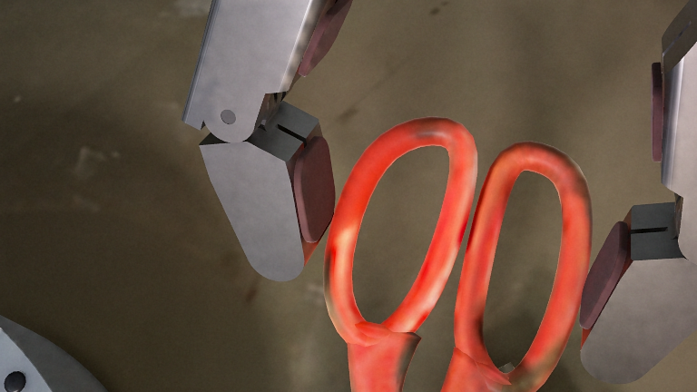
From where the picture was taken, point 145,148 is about 20.0 inches away.
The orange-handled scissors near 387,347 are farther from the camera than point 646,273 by 1.8 inches.
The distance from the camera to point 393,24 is 20.6 inches.
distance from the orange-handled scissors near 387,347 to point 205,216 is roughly 8.8 inches
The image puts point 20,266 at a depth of 19.2 inches.
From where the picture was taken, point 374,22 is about 20.7 inches away.
